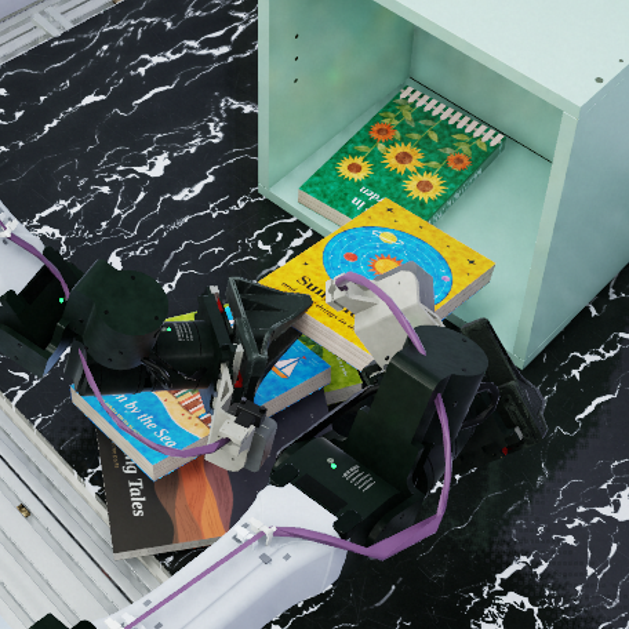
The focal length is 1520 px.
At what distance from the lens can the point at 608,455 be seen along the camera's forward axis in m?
1.414

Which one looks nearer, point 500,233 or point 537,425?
point 537,425

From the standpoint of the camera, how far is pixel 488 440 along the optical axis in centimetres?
110.8

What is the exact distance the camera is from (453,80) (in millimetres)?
1657

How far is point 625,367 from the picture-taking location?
4.850 ft

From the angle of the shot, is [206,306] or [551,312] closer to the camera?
[206,306]

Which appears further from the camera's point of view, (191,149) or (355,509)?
(191,149)

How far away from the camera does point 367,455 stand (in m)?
1.008

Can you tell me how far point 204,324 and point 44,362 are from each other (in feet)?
0.439

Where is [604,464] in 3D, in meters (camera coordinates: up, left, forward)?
(-0.139, -0.269, 1.408)

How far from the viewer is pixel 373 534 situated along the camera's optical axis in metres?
0.962

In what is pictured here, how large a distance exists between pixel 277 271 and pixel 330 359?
0.137m

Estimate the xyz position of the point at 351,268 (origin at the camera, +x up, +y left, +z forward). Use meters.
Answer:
(0.042, -0.033, 1.370)

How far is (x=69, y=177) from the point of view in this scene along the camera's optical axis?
1616 mm

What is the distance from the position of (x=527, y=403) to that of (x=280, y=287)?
0.300 m

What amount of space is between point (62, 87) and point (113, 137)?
0.099m

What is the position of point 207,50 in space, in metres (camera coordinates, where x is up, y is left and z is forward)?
(0.304, 0.123, 1.746)

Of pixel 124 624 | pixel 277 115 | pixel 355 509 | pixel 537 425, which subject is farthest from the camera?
pixel 277 115

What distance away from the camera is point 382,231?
55.98 inches

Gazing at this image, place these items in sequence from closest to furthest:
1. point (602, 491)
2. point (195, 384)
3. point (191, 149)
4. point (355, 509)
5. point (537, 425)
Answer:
point (355, 509), point (537, 425), point (195, 384), point (602, 491), point (191, 149)

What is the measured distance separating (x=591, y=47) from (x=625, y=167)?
169mm

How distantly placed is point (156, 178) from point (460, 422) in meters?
0.698

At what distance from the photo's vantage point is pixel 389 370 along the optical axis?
97.9 centimetres
